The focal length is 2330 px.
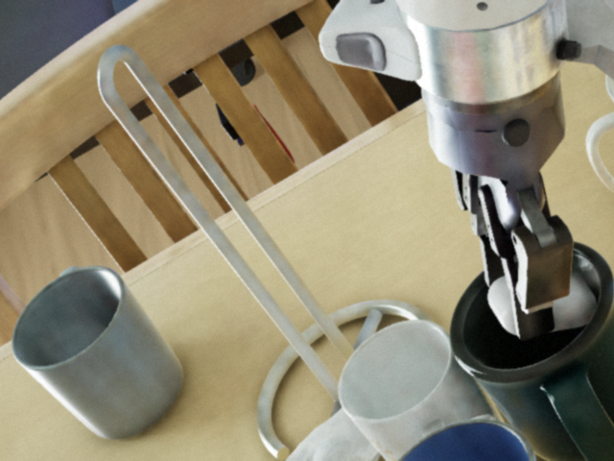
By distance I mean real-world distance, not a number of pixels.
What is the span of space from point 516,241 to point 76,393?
1.352 feet

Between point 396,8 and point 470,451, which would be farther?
point 470,451

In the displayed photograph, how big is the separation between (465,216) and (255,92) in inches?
63.51

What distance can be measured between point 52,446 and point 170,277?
0.501ft

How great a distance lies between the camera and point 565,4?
4.137 feet

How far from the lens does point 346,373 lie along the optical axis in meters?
1.398

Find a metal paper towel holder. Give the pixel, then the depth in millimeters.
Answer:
(395,306), 1528 millimeters

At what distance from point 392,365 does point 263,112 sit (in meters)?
1.722

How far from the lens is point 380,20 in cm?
122.2

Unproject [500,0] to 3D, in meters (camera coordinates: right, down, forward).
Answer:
(0.097, -0.116, 1.172)

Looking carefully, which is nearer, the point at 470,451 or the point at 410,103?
the point at 470,451

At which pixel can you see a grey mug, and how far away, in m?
[108,368], 1.539 m

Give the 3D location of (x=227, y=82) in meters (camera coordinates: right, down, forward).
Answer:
(-0.061, -0.114, 1.784)

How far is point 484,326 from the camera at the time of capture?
1381mm

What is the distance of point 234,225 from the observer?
1685 millimetres

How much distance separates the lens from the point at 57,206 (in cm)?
321.3

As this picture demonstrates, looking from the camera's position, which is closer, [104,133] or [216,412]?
[216,412]

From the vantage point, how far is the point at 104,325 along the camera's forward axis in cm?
161.7

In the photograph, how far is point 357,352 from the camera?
4.606 ft
